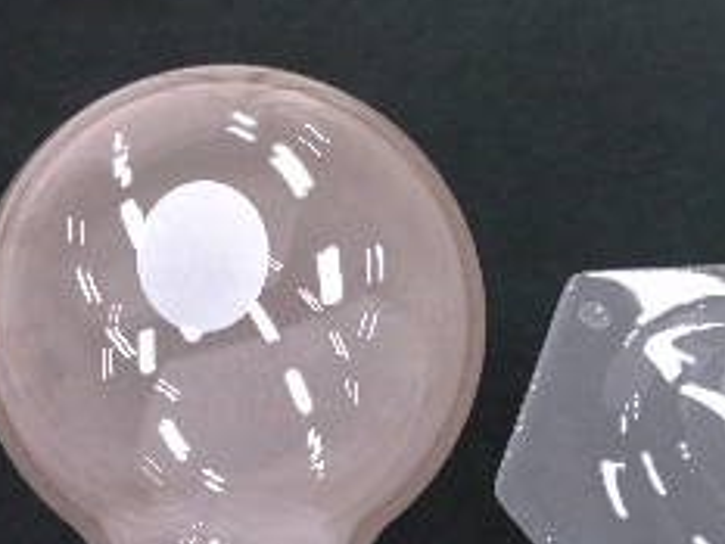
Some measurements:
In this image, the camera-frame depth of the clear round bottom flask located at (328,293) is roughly 7cm.
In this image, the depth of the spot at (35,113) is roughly 14cm.
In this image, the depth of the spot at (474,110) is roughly 15cm.
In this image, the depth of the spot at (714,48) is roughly 17cm.
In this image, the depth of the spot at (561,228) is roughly 14cm.
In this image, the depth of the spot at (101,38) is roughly 15cm.
